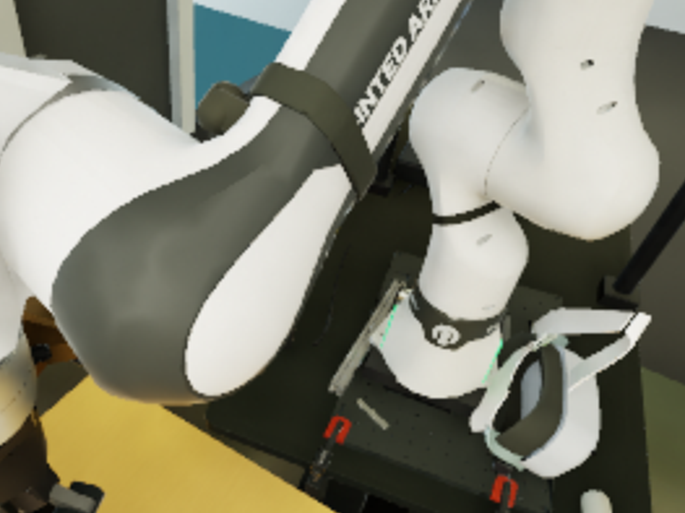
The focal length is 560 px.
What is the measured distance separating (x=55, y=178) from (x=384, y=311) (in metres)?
0.78

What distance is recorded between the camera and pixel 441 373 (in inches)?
30.43

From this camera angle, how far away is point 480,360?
77.9 centimetres

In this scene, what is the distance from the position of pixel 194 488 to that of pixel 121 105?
600 millimetres

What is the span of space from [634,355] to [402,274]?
39.5cm

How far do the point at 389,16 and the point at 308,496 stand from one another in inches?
25.96

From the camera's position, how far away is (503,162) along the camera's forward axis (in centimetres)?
60.2

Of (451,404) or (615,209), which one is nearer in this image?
(615,209)

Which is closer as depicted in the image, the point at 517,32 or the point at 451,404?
the point at 517,32

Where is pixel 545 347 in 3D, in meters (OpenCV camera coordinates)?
(0.261, 0.129, 0.796)

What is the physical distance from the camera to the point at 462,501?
725 mm

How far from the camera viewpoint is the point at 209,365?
0.19 m

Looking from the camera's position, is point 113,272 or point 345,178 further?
point 345,178

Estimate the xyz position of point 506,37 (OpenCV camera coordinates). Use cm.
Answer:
(13.2, -18.0, 55.0)

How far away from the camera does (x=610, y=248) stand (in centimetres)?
124.6

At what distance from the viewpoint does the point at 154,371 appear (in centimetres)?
17.9

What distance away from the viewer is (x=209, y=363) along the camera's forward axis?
186mm
